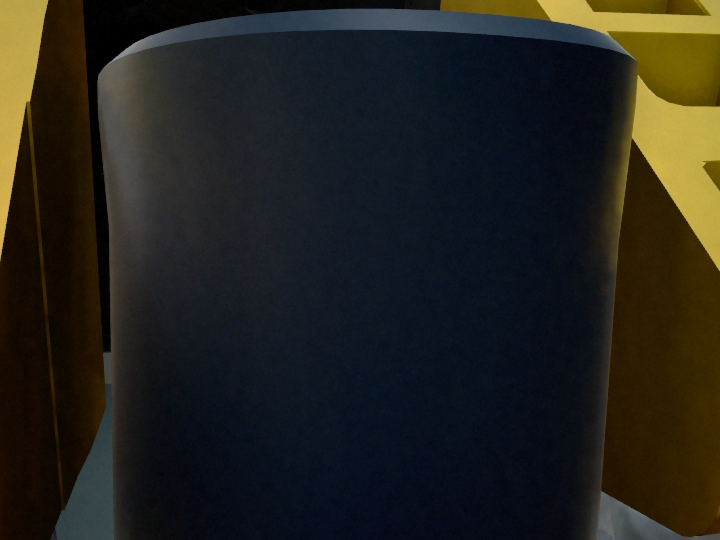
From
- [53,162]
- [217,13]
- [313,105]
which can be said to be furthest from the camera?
[217,13]

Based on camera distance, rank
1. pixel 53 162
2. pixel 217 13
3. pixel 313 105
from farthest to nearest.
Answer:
pixel 217 13
pixel 53 162
pixel 313 105

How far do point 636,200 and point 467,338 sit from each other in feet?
0.074

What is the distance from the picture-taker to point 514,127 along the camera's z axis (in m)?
0.040

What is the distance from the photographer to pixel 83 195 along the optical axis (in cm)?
7.9

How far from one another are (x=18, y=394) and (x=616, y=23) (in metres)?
0.051

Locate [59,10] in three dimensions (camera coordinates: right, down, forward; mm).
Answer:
(-22, -19, 64)

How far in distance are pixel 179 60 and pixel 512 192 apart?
0.017 metres

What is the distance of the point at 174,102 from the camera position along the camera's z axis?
0.140ft

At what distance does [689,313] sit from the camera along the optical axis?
0.171 ft

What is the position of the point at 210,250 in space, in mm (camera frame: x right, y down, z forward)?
(-7, -1, 42)

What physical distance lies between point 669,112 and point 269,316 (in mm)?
34

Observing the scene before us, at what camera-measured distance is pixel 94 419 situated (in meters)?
0.085

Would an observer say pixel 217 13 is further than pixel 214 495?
Yes

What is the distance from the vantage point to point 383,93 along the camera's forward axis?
0.125ft

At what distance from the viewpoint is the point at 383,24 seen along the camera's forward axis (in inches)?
1.49

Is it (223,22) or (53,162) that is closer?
(223,22)

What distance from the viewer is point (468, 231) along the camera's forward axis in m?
0.040

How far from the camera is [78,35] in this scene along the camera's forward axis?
77mm

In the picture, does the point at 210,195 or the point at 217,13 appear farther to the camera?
the point at 217,13

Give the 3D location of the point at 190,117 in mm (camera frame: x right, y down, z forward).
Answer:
(-8, -7, 42)

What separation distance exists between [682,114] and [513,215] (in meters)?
0.026
